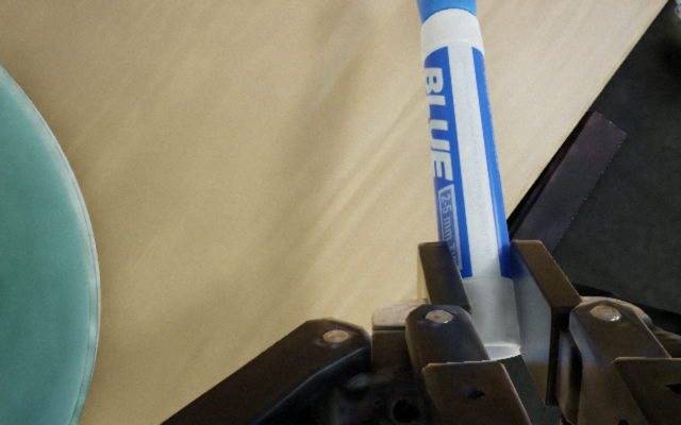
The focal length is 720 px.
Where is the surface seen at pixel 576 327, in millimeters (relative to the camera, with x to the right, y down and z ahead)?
(41, 20, 125)

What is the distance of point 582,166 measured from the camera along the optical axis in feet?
3.37

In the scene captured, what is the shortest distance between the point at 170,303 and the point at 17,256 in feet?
0.16

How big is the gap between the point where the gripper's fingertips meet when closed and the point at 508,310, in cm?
1.4

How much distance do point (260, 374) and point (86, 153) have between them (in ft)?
0.49

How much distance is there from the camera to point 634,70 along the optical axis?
109.4cm

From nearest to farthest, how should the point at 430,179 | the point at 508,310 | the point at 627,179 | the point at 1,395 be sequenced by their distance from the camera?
the point at 508,310 < the point at 1,395 < the point at 430,179 < the point at 627,179

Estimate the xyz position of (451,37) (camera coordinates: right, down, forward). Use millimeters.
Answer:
(29, -46, 190)

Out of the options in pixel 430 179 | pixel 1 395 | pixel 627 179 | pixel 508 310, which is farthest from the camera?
pixel 627 179

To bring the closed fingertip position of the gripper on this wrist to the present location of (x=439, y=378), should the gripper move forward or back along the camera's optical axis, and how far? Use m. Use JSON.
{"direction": "back", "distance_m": 0.073}

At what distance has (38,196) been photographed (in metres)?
0.22

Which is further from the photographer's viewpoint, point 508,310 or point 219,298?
point 219,298

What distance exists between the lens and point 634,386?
98 millimetres

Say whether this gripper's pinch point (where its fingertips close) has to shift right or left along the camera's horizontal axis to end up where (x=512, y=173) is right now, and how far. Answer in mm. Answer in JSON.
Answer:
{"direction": "right", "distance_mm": 28}

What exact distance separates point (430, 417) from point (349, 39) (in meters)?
0.17

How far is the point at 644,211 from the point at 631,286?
0.12 metres

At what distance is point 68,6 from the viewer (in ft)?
0.76

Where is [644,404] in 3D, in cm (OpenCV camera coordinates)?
(4.0, 2.5, 9.4)

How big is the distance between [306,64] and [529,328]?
0.421ft

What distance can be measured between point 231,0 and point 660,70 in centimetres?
101.8

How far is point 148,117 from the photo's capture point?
0.24 meters

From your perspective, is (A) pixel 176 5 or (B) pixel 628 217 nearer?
(A) pixel 176 5

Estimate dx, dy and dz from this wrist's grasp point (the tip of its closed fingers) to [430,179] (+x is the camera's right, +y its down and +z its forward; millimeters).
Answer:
(-2, -27, 78)

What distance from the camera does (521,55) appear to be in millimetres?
255

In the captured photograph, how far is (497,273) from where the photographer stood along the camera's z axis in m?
0.16

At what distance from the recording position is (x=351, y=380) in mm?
118
